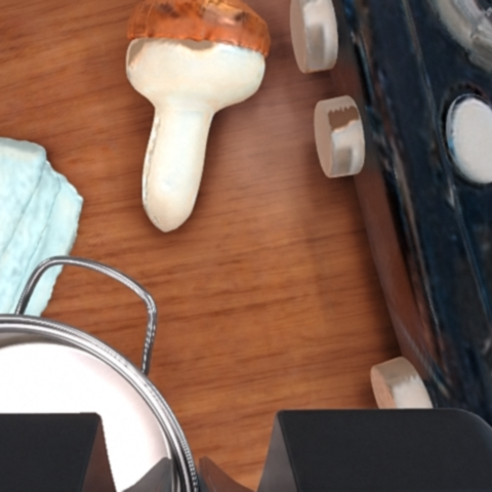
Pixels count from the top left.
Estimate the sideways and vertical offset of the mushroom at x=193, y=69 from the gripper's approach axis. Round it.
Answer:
right by 1 cm / up by 9 cm
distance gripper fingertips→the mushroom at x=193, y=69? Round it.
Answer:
13 cm
